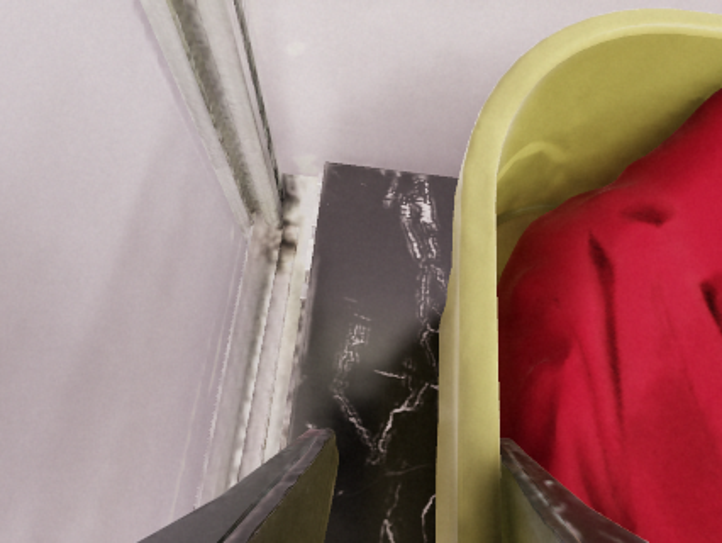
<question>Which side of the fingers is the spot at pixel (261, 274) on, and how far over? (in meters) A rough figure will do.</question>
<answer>Maybe 0.10 meters left.</answer>
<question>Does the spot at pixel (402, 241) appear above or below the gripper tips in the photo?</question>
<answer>In the photo, the spot at pixel (402, 241) is above the gripper tips.</answer>
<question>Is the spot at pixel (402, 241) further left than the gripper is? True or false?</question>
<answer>true</answer>
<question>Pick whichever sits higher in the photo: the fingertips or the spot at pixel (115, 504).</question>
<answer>In the photo, the fingertips appear higher than the spot at pixel (115, 504).</answer>
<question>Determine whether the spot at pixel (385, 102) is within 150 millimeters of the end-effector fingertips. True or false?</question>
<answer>false</answer>
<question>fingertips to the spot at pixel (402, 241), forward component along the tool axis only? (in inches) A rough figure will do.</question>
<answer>Around 7 inches forward.</answer>
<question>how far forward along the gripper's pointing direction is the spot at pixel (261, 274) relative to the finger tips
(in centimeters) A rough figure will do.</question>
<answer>Approximately 18 centimeters.</answer>
